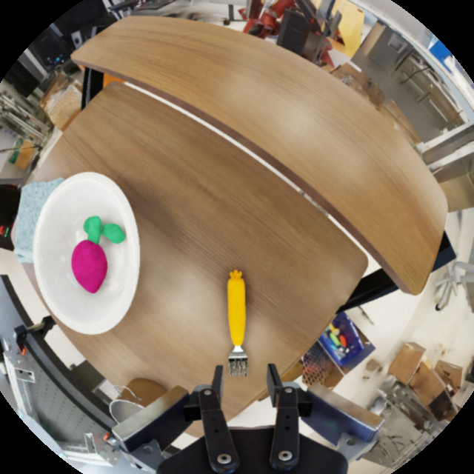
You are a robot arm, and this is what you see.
point 115,309 forward distance from tips along the approach axis: 32 millimeters
point 78,221 left/right of gripper: left
the plush beet observed depth: 204 millimeters
